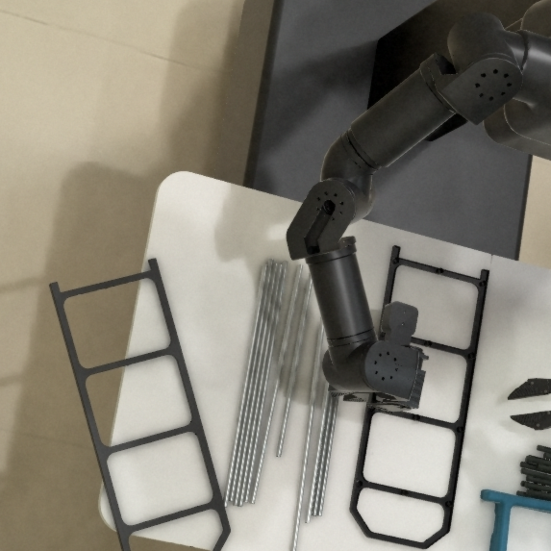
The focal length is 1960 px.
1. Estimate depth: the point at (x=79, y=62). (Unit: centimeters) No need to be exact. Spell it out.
Three hundred eighty-nine centimetres.
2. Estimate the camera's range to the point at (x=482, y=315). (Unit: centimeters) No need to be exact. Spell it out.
Three hundred forty-one centimetres.
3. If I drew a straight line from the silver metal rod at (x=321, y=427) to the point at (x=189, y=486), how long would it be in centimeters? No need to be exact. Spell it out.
Twenty-five centimetres.
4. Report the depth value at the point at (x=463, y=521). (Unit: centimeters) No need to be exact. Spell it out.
Three hundred thirty-four centimetres.
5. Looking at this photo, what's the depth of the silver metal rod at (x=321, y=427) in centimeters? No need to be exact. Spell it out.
Three hundred twenty-seven centimetres.
